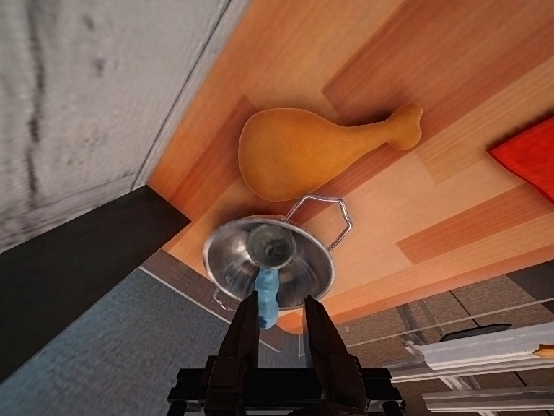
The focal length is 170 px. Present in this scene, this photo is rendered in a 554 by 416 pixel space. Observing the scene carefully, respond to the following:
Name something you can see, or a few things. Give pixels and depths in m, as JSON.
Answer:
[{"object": "chicken drumstick", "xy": [306, 150], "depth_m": 0.078}]

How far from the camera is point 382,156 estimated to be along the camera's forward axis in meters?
0.100

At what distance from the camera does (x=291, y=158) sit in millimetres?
79

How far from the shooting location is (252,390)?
71mm

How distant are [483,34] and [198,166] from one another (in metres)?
0.160

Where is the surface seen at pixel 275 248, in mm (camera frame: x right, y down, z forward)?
(-1, 33, 134)

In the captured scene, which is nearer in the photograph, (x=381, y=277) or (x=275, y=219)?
(x=275, y=219)

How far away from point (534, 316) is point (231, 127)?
1.710m

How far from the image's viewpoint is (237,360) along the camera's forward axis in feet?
0.244

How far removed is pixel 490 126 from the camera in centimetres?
8.6

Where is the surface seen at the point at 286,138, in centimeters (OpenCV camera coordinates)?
(0.5, -3.3, 7.7)

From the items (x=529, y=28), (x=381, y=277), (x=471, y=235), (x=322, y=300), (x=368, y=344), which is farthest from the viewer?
(x=368, y=344)

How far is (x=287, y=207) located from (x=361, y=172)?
0.180 feet

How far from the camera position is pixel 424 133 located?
9.1 cm

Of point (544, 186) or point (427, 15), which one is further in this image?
point (544, 186)

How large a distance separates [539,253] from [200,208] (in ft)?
0.831

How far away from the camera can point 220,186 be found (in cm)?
12.5

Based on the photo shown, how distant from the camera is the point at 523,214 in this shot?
106 mm
